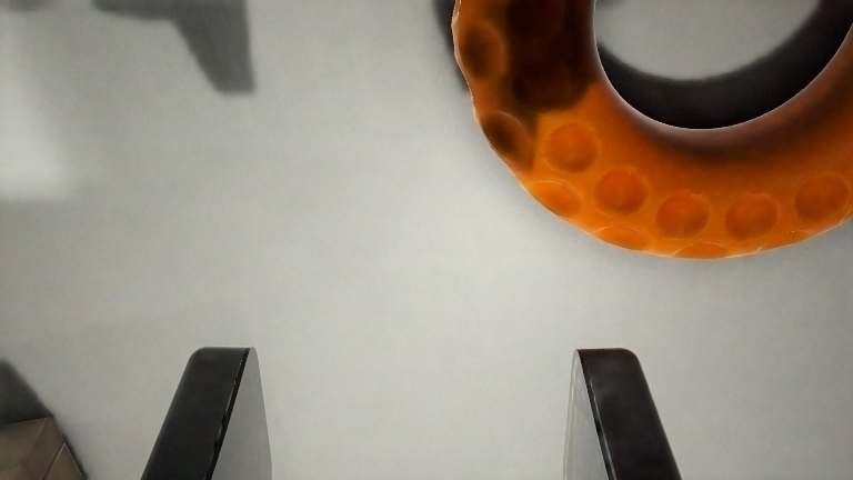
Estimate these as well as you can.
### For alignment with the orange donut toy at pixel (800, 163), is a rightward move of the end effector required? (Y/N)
Y.

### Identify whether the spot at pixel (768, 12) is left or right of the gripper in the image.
Right.

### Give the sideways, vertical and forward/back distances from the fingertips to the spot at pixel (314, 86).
0.7 inches to the left, 0.6 inches up, 2.6 inches forward.

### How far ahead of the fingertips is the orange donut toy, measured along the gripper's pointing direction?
1.8 inches.

